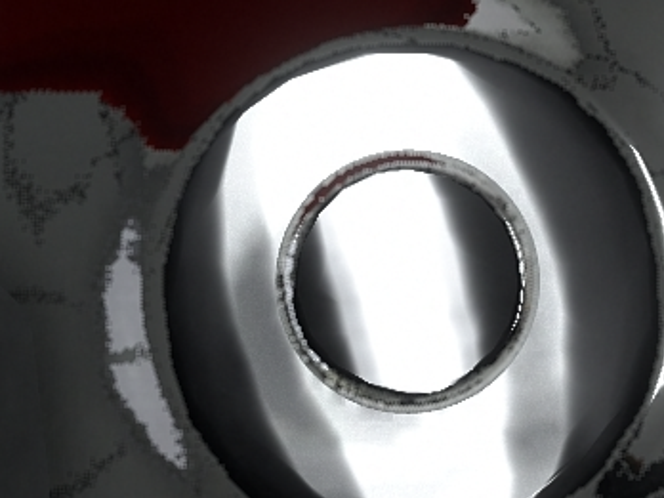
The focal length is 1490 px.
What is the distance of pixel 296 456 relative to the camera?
102mm

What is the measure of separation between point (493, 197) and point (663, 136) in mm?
16

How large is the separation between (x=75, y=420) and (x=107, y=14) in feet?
0.094

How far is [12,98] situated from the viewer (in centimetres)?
10.7

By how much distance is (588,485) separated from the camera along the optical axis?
100 millimetres

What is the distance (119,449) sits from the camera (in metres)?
0.104

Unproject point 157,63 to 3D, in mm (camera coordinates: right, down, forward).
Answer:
(-12, -13, 106)

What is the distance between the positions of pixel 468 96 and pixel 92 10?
0.028 meters

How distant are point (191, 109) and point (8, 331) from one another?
0.110 ft

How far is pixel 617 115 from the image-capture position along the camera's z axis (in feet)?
0.334

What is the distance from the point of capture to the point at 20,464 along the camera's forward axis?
76mm

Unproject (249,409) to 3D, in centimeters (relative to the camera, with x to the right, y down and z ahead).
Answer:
(-0.6, 1.1, 10.2)

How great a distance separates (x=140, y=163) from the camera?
0.104 meters

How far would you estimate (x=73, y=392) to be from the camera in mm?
105

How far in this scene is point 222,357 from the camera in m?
0.103

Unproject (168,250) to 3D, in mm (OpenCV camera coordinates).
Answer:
(-11, 0, 103)
